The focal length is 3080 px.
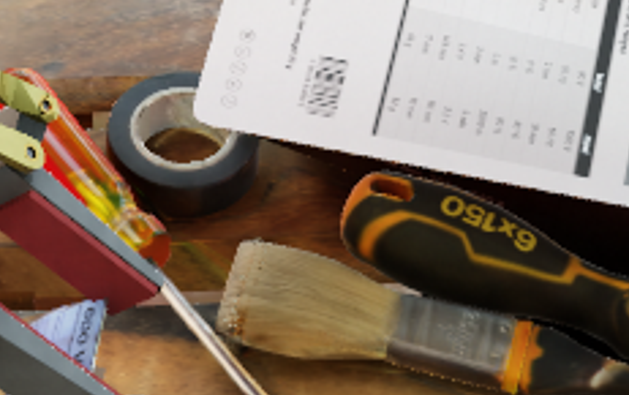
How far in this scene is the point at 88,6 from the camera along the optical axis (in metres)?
1.178

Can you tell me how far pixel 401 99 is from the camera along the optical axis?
1053mm

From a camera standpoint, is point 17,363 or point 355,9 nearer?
point 17,363

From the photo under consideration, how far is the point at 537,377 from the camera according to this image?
106.0 cm

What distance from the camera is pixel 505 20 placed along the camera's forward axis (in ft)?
3.543

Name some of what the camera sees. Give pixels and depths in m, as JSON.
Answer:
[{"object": "paintbrush", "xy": [401, 330], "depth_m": 1.066}]

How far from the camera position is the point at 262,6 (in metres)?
1.072

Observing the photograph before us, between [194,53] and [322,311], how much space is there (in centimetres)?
14.8

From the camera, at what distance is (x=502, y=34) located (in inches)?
42.35

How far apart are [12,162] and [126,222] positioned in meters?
0.145

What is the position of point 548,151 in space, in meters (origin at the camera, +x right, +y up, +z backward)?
(0.079, 0.016, -1.044)

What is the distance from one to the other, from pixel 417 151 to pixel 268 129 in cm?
5.1

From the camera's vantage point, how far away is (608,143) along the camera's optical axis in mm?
1049

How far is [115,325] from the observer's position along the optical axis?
3.547 ft

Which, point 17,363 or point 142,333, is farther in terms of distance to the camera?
point 142,333

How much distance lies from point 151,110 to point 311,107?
97 millimetres

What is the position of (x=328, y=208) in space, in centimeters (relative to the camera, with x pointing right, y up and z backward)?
(0.5, -0.4, -112.1)
